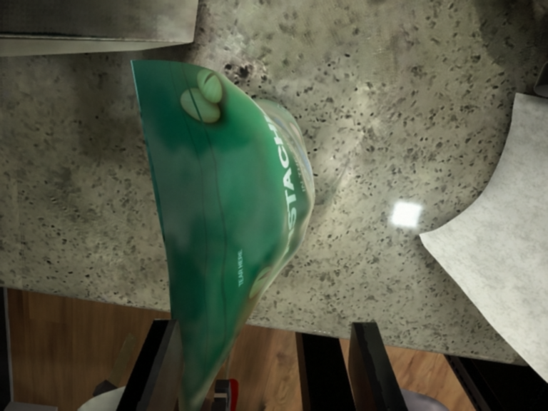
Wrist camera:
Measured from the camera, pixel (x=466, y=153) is 28.8cm away.
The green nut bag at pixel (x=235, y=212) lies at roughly 14.0cm from the camera.
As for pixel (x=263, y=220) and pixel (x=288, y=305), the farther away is pixel (x=288, y=305).
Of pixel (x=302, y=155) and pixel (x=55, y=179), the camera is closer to pixel (x=302, y=155).
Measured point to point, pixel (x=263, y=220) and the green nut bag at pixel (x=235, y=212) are 2.0cm apart.
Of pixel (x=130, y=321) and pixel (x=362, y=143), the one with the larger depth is pixel (x=130, y=321).
